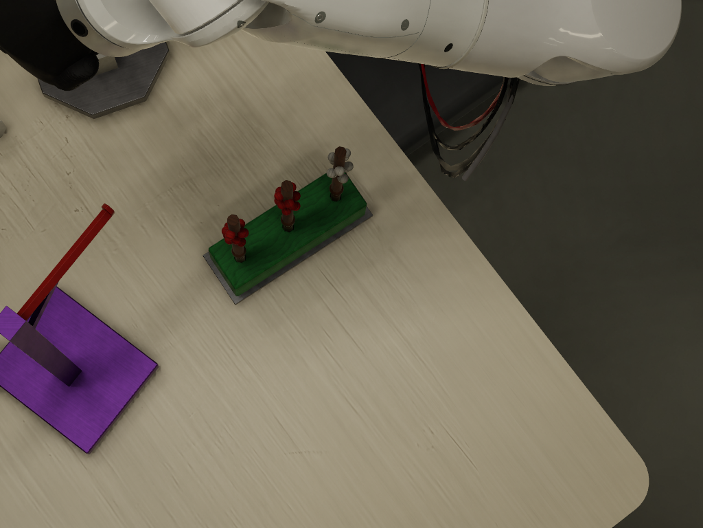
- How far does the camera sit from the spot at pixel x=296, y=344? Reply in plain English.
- Close to 1.41 m.
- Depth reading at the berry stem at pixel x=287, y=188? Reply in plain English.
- It's roughly 1.24 m from the lens.
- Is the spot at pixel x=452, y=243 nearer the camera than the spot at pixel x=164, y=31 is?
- No.
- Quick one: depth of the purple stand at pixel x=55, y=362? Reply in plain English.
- Roughly 1.26 m from the viewpoint.
